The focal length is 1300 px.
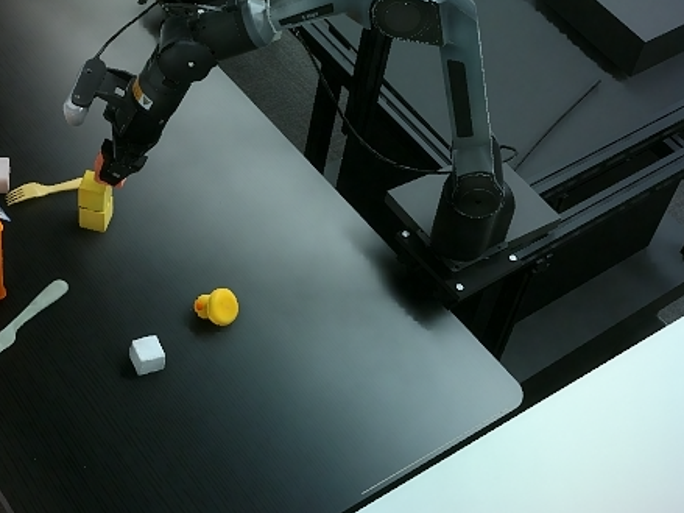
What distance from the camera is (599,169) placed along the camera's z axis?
1.857 meters

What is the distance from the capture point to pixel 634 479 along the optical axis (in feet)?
5.005

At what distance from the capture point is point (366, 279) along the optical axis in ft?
5.496

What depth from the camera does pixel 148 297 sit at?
159.7 centimetres

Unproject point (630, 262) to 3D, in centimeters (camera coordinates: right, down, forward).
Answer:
(54.2, 1.2, 245.9)

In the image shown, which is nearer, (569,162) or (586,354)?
(569,162)

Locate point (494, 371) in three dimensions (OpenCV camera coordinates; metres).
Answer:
(0.188, 0.142, 1.608)

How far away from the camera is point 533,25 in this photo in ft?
6.767

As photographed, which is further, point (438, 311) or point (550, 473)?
point (438, 311)

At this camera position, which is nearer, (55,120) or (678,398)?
(678,398)

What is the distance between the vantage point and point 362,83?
1746mm

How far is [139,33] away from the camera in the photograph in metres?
1.930

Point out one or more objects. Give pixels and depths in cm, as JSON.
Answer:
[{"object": "yellow fork", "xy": [33, 191], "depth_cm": 166.6}, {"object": "knife", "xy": [36, 307], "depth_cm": 154.9}, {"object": "white cube", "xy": [150, 350], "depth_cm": 151.1}]

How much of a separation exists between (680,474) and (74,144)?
89.1 cm

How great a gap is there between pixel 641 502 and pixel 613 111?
2.215ft

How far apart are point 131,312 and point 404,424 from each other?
35.8 cm

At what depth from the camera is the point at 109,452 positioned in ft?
4.724

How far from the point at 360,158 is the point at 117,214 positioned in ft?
2.254
